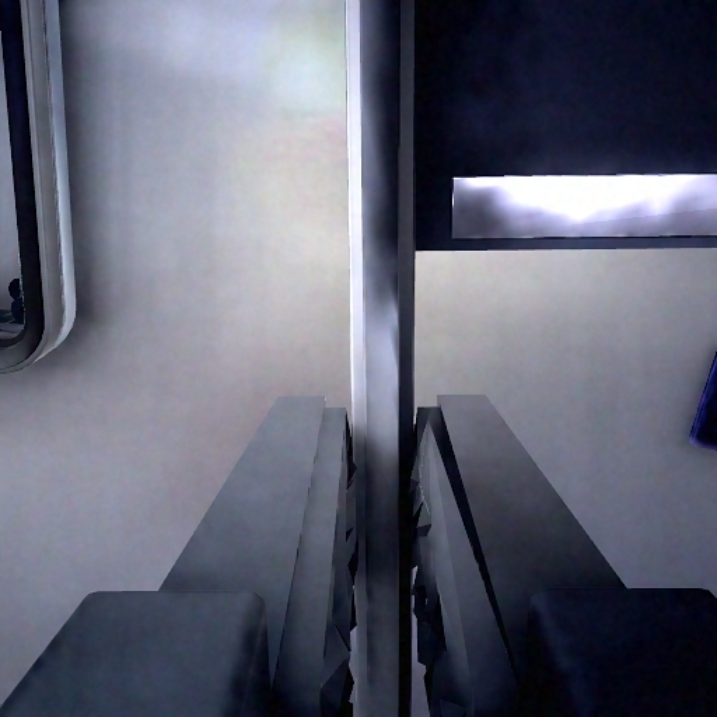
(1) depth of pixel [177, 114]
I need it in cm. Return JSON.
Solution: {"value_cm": 14.7}
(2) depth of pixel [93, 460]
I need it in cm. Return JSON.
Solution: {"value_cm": 16.6}
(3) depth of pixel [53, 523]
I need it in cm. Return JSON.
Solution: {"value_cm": 17.0}
